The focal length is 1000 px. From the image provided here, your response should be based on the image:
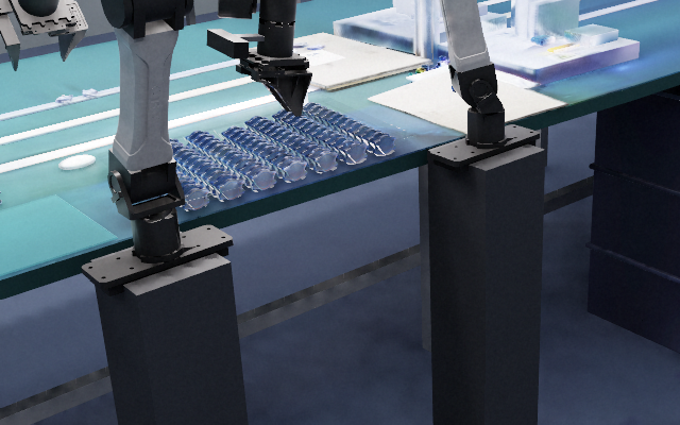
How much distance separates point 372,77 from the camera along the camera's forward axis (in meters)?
2.11

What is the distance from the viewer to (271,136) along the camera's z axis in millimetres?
1720

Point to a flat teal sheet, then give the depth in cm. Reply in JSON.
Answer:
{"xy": [22, 237], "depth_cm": 143.8}

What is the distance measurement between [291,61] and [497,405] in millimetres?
729

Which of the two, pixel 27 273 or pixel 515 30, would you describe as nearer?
pixel 27 273

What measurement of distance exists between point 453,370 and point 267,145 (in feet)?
1.77

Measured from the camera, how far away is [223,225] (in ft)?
4.97

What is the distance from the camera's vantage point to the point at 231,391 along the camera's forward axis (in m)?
1.41

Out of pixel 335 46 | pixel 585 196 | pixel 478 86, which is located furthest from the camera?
pixel 585 196

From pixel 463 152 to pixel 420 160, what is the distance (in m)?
0.09

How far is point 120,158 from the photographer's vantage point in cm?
127.8

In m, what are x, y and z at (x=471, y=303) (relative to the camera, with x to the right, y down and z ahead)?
(0.227, 0.157, 1.725)

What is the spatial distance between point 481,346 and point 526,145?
1.175 feet

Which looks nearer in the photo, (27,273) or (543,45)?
(27,273)

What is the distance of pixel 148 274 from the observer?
130.9 centimetres

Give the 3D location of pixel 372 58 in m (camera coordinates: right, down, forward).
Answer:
(0.073, -0.344, 2.231)

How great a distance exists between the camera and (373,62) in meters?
2.21

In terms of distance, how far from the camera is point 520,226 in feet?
5.55
